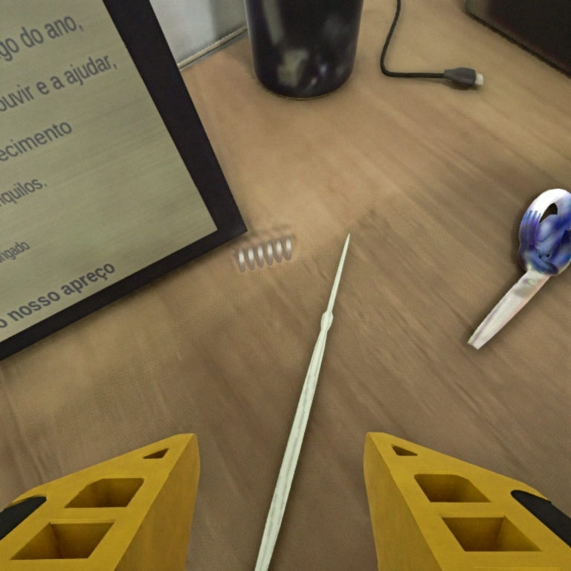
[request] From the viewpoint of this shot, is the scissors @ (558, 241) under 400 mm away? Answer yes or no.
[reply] yes
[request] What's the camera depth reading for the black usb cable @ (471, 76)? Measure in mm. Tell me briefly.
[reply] About 241 mm from the camera.
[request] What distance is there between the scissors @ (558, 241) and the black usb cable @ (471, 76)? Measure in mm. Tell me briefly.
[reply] Straight line: 143 mm.
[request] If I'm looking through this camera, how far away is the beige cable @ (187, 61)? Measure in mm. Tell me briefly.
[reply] Maybe 274 mm.
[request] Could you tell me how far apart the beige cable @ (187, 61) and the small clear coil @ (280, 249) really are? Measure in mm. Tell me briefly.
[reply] 206 mm or so.
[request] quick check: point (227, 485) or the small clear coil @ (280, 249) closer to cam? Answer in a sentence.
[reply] I'd say point (227, 485).
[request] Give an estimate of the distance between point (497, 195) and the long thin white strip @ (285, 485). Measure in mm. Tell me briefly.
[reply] approx 212 mm
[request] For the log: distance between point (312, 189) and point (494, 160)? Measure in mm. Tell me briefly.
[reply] About 126 mm, straight-line.
